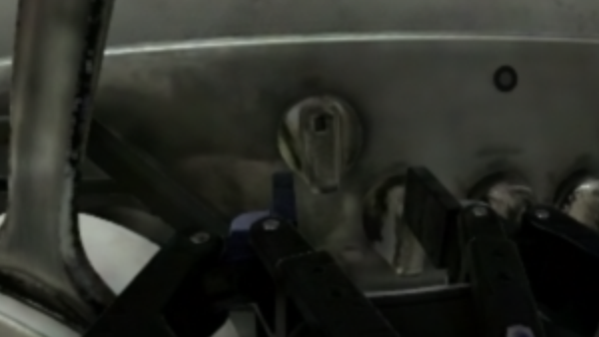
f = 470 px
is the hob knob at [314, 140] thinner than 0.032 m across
Nope.

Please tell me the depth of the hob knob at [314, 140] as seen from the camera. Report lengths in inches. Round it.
8

